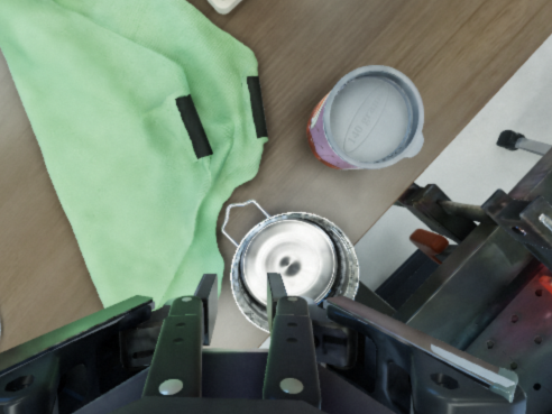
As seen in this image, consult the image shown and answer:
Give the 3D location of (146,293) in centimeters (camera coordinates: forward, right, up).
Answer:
(23.7, -10.7, -7.1)

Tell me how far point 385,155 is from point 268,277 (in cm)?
12.4

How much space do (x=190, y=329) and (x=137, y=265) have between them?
0.584 ft

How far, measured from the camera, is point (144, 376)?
0.072m

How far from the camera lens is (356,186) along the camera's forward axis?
263 millimetres

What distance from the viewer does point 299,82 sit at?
0.248m

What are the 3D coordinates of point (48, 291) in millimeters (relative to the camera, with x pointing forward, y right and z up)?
(238, -195, -72)

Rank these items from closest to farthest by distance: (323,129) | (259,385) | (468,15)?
1. (259,385)
2. (323,129)
3. (468,15)

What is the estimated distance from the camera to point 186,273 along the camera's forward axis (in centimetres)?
24.5

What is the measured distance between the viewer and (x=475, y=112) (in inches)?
10.60

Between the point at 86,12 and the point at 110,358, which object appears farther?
the point at 86,12

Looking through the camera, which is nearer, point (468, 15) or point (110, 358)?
point (110, 358)

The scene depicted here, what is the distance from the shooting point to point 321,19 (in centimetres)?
24.6

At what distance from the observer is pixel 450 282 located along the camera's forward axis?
23.4cm

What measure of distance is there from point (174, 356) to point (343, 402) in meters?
0.041

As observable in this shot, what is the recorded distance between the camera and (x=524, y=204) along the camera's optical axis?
7.77 inches

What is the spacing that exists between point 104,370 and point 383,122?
8.21 inches
